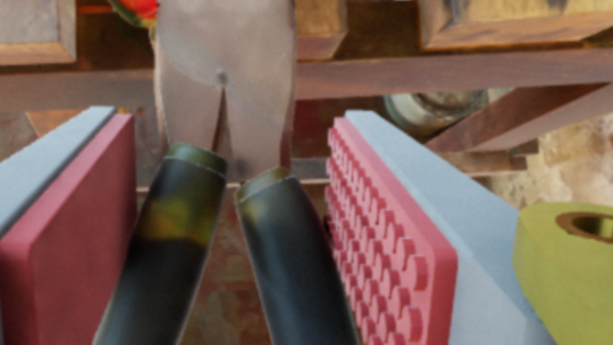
Tell me which of the spot at [558, 79] and the spot at [216, 217] is more distant from the lens. -> the spot at [558, 79]
Would you say the spot at [37, 230] is behind the spot at [426, 34], depth-wise, from the camera's view? -> nope
How far is the spot at [216, 217] from the spot at [512, 157] (centimetres)? Round it. Write numbers in words. -> fifty-six centimetres
Which is further off, the spot at [335, 295] or the spot at [512, 157]? -> the spot at [512, 157]
distance camera the spot at [602, 173]
Report lengths in centimetres. Round it. Write numbers in words. -> seventy-two centimetres
Next, the distance between the spot at [602, 173] and the spot at [426, 34]. Report lengths in centimetres. Round it. Write numbers in words. -> sixty centimetres
Estimate the distance that separates the spot at [37, 230] and the spot at [558, 79]. Report lengths in centimetres. Round it. Write numbers in words. -> twenty-four centimetres
